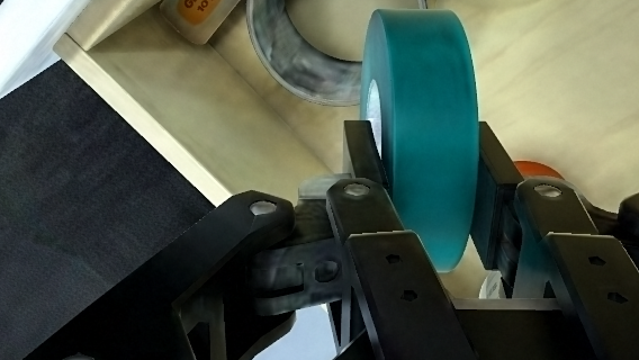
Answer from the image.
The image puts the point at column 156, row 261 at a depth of 11cm.
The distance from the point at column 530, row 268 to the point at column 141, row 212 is 136cm.
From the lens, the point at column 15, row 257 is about 157cm away.
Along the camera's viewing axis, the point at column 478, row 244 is 15cm out.
